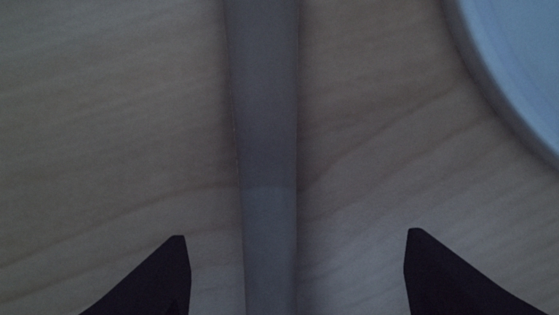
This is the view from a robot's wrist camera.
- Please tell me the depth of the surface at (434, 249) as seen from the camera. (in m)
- around 0.10 meters
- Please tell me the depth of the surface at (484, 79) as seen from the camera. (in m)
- around 0.15 meters
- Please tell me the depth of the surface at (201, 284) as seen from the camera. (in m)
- around 0.16 meters
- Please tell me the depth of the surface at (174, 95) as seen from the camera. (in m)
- around 0.16 meters
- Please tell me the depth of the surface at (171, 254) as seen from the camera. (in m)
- around 0.10 meters
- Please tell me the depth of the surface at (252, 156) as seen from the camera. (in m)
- around 0.13 meters
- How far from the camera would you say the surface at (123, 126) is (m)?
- around 0.16 meters
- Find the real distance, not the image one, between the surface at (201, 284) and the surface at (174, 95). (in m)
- around 0.06 meters
